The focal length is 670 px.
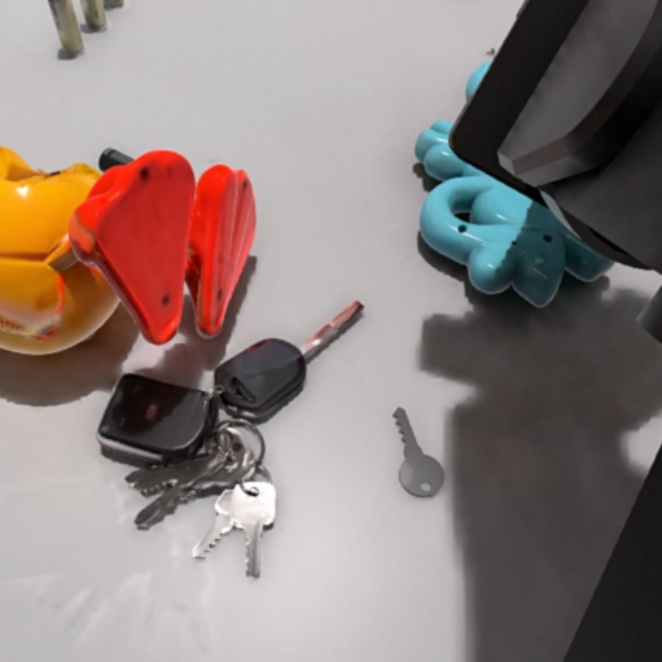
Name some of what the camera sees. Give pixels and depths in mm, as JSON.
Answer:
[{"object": "single grey key", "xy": [424, 473], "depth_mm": 283}, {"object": "yellow toy duck", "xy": [49, 294], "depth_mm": 254}]

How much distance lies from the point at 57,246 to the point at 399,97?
0.254 meters

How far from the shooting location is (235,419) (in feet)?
0.951

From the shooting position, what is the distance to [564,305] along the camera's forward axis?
34.0cm

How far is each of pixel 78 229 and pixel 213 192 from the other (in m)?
0.080

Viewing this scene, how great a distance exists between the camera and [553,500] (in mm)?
282

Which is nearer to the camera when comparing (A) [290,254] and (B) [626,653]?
(A) [290,254]

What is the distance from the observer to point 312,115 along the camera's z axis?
1.342ft

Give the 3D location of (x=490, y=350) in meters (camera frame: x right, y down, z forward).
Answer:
(0.076, 0.010, 0.323)

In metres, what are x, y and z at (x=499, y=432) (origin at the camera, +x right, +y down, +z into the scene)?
(0.075, 0.045, 0.299)

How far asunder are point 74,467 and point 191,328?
8.3cm

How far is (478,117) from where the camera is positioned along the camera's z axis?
0.229m

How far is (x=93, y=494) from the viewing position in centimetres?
27.2

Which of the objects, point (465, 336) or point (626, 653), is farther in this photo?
point (626, 653)

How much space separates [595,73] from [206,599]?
0.710 ft

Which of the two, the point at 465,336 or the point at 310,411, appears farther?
the point at 465,336

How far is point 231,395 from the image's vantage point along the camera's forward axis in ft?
0.955

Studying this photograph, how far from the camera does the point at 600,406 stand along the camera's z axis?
1.014 ft
